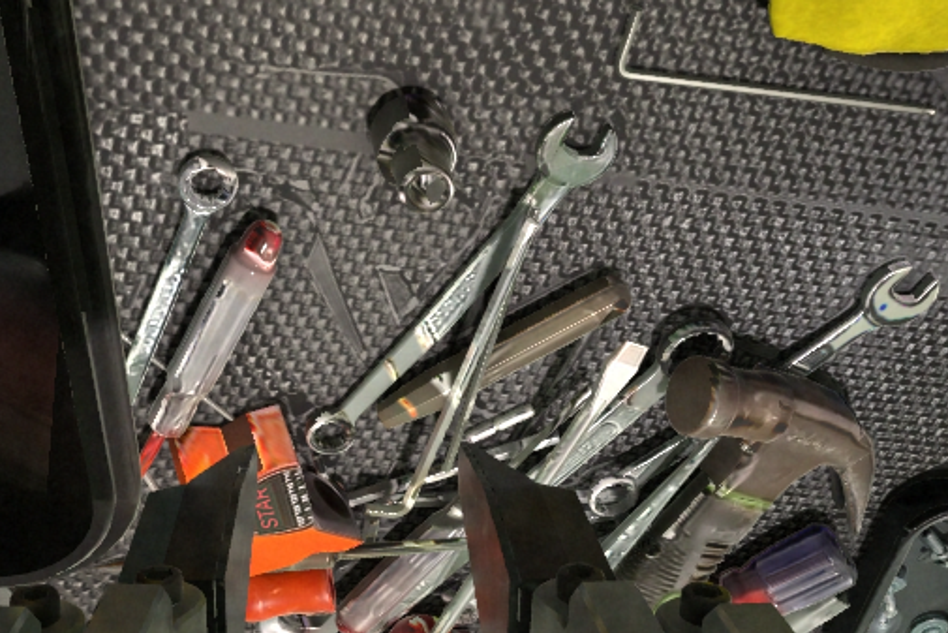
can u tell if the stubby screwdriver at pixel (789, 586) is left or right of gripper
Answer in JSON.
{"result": "right"}

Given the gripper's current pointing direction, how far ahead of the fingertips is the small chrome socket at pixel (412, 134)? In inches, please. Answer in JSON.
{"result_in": 5.4}

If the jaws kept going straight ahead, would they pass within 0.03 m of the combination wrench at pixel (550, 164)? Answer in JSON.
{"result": false}

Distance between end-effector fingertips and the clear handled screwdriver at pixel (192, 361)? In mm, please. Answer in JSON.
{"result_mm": 173}

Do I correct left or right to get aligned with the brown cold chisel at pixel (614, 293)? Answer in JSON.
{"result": "right"}

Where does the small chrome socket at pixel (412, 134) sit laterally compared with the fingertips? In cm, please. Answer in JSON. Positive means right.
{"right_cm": 1.6}

